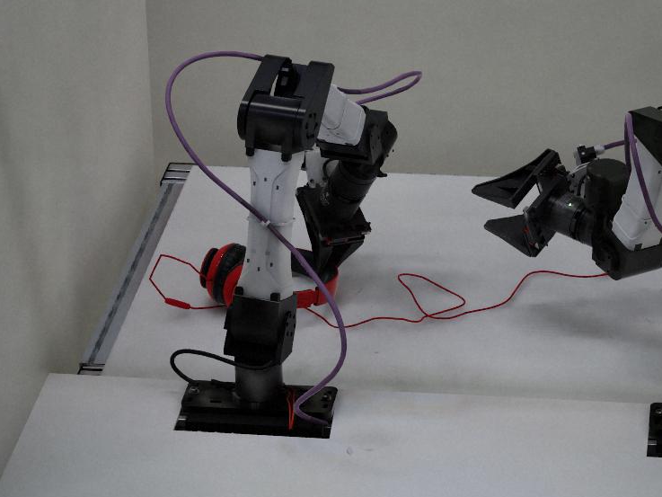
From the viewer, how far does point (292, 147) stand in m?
3.245

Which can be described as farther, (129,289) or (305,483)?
(129,289)

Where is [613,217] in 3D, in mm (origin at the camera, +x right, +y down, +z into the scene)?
(377, -42, 3394)

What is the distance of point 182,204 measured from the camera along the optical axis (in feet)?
12.920

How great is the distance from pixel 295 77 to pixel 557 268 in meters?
0.617

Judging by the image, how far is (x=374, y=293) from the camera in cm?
365.8

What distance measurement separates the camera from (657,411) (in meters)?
3.288

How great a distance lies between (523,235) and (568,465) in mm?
441

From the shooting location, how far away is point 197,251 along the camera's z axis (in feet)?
12.444

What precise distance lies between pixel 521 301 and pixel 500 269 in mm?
105

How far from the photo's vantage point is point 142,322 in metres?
3.597

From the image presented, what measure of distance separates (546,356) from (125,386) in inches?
22.68

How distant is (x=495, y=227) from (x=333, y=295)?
25.3 centimetres

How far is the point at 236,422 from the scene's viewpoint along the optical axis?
10.896 feet

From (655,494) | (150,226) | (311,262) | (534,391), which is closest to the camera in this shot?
(655,494)

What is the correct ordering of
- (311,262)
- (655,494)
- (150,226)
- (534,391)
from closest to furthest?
(655,494) → (534,391) → (311,262) → (150,226)

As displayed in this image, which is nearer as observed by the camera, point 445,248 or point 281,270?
point 281,270

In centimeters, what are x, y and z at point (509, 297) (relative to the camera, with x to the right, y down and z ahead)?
(25.4, 7.0, 362.3)

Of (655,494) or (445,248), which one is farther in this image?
(445,248)

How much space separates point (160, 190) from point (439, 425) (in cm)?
89.1

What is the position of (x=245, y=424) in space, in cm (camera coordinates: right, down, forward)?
(-11.1, 23.0, 331.7)

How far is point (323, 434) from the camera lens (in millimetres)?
3333

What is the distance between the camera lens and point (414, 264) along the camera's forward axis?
3.736 metres
